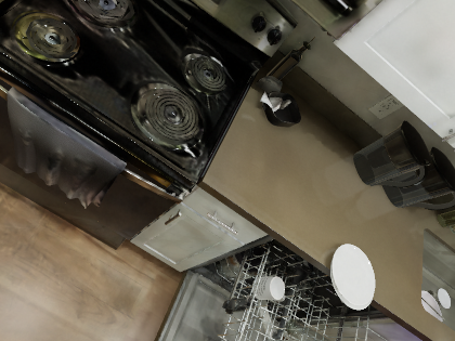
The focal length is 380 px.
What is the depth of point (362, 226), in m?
1.452
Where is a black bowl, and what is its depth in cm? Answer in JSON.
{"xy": [285, 115], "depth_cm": 148.4}
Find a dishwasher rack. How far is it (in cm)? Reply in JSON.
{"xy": [303, 270], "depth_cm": 154.8}
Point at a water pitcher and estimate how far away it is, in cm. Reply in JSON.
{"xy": [411, 154], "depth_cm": 137.2}
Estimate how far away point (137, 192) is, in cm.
131.2
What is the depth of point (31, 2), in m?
1.123
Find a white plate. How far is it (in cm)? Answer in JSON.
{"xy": [349, 267], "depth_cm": 129.7}
